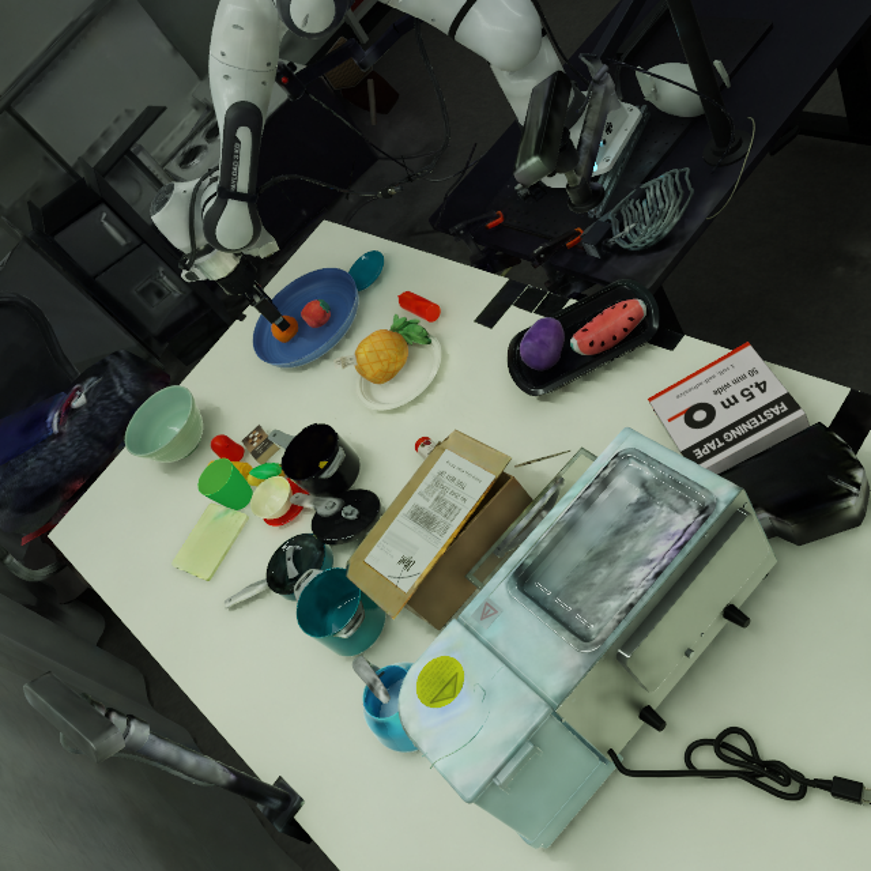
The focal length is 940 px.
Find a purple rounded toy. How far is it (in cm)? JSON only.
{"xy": [539, 338], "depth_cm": 151.1}
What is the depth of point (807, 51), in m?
1.754
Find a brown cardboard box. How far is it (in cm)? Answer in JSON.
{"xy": [432, 521], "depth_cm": 133.2}
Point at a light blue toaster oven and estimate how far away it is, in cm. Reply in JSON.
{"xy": [517, 734], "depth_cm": 98.8}
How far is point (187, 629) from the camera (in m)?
1.618
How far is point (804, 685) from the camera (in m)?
1.086
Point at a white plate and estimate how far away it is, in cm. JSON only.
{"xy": [404, 385], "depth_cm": 169.7}
